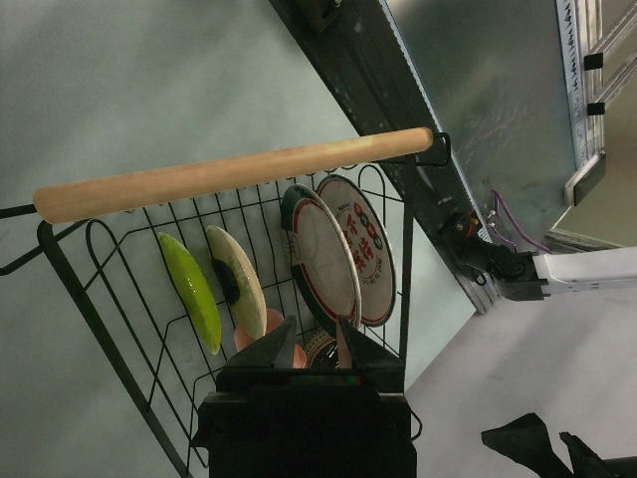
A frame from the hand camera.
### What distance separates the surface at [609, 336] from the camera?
580 mm

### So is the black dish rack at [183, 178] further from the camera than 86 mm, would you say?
yep

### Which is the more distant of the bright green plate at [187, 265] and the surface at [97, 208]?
the bright green plate at [187, 265]

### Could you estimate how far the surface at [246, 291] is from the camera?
329 mm

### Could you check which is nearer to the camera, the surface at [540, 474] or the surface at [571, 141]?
the surface at [540, 474]

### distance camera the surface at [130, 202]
134 mm

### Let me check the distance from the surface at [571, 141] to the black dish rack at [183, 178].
903 mm

